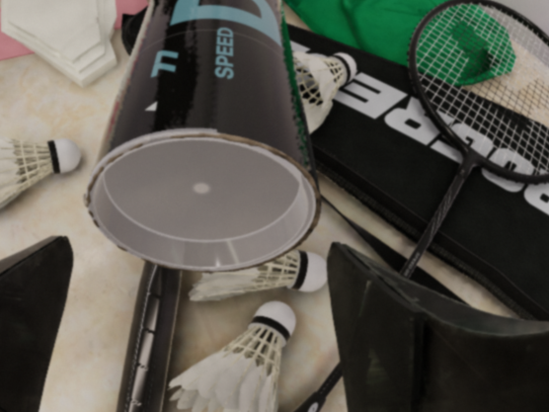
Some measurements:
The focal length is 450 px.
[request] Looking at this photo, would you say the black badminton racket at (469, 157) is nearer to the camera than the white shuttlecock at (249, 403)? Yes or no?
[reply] no
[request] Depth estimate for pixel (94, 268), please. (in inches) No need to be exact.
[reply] approx. 11 inches
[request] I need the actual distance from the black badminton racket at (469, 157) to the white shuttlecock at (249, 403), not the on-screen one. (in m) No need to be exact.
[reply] approx. 0.24 meters
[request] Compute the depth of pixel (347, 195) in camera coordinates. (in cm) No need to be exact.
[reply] approx. 35 centimeters
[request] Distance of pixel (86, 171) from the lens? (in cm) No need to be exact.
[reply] approx. 33 centimeters
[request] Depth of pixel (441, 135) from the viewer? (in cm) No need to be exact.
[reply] approx. 35 centimeters
